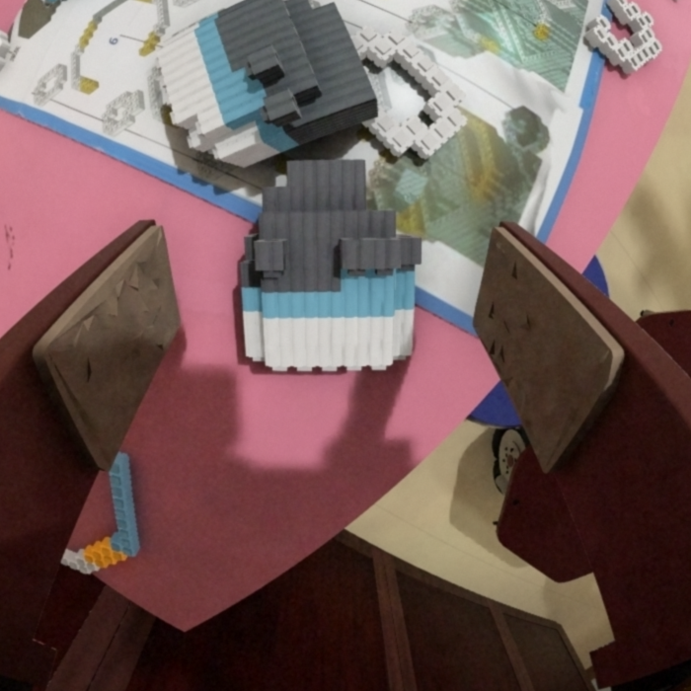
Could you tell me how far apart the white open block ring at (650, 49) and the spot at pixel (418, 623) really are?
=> 97.4 cm
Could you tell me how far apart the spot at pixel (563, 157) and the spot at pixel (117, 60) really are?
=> 14.9 cm
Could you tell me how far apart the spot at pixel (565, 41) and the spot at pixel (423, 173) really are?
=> 7.8 cm
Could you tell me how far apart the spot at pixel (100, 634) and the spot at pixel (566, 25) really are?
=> 60.3 cm
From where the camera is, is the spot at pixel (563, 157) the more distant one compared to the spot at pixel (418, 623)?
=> nope
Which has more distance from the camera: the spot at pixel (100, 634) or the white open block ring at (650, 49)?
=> the spot at pixel (100, 634)
